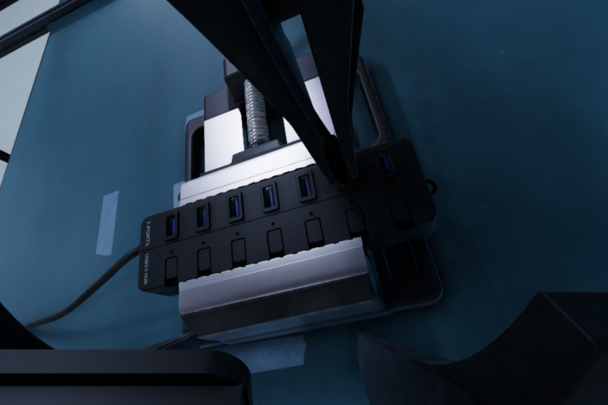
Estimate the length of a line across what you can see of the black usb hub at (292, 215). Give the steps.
Physical size ≈ 16.5 cm
Edges: (139, 252), (435, 182)
Apparent size = √((435 − 139)² + (252 − 182)²) = 304 px
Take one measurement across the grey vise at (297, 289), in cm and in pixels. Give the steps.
Physical size ≈ 13.8 cm
Edges: (179, 312), (434, 264)
Apparent size = √((434 − 179)² + (312 − 264)²) = 259 px
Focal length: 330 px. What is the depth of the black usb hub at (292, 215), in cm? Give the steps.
Distance = focal length × physical size ÷ apparent size = 330 × 16.5 ÷ 304 = 17.9 cm
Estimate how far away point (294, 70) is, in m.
0.136
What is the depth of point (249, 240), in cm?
17.3
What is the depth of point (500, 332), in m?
0.167
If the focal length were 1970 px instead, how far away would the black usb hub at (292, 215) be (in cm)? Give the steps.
Distance = focal length × physical size ÷ apparent size = 1970 × 16.5 ÷ 304 = 106.9 cm
